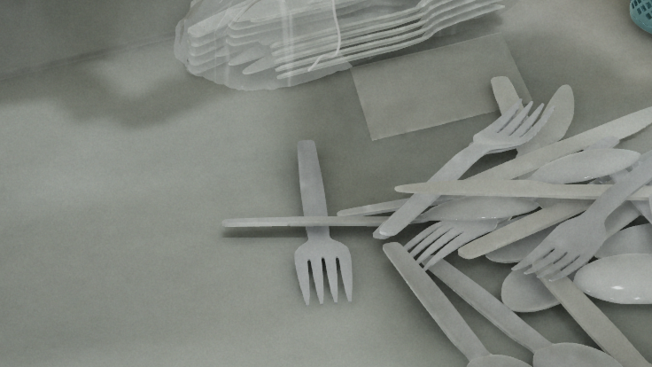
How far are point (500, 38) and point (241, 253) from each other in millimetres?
277

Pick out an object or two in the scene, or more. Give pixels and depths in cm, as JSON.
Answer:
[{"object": "white spoon", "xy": [476, 355], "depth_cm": 96.0}, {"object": "white plastic knife", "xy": [492, 188], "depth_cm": 106.6}, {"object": "white plastic fork", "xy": [481, 138], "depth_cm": 112.4}]

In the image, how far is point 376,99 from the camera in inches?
47.34

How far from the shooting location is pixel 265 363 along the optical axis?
0.96 metres

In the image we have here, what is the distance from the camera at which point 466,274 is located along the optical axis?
1.03 meters

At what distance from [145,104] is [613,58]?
10.16 inches

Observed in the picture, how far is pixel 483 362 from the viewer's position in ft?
3.10

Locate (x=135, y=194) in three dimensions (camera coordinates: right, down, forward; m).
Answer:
(-0.094, 0.005, 1.115)

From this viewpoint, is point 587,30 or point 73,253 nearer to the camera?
point 73,253

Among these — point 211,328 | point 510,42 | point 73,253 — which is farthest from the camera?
point 510,42

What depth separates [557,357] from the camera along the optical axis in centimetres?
94.0

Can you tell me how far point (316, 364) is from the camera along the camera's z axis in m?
0.96

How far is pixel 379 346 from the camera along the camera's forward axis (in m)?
0.97

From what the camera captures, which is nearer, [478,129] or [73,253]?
[73,253]

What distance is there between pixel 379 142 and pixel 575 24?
186mm

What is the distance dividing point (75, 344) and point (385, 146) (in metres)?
0.23

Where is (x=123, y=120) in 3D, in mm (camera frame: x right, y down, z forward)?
(-107, -34, 1194)

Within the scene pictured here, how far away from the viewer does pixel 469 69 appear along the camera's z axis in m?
1.23
